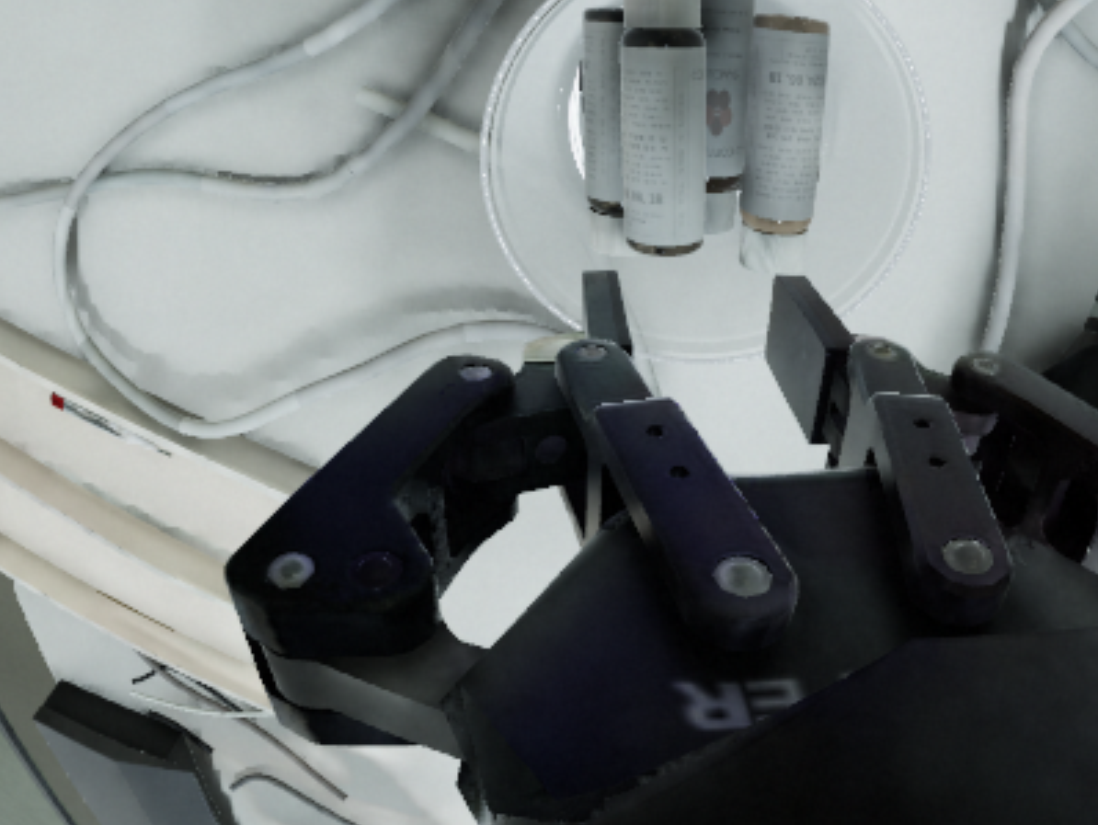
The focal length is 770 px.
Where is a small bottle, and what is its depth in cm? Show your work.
Position in the image: (660, 89)
Edge pixels: (620, 117), (706, 117)
Span in the image = 706 - 620 = 86 px
Physical span ≈ 2.3 cm
Distance from the camera = focal length × physical span / span in the image = 770 × 2.3 / 86 = 20.6 cm
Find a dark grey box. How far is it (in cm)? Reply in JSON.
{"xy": [133, 807], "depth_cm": 47.1}
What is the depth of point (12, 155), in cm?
29.3
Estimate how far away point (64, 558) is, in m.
0.41
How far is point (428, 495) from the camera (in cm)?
10.0
